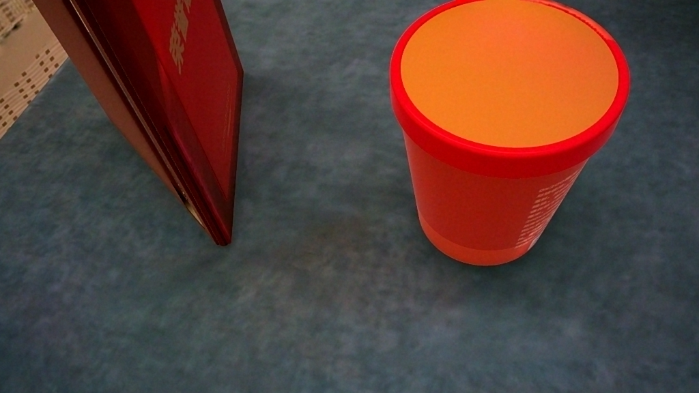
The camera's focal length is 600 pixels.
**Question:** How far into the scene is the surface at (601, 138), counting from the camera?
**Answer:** It's roughly 0.264m from the lens.

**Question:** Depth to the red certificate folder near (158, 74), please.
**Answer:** Around 0.283m.

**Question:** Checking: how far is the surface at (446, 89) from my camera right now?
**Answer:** The camera is 0.279m from the surface at (446, 89).

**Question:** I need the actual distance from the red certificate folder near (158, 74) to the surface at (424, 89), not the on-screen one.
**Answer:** Just about 0.125m.

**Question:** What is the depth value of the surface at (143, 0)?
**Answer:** The camera is 0.270m from the surface at (143, 0).

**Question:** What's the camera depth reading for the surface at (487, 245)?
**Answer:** 0.337m or so.

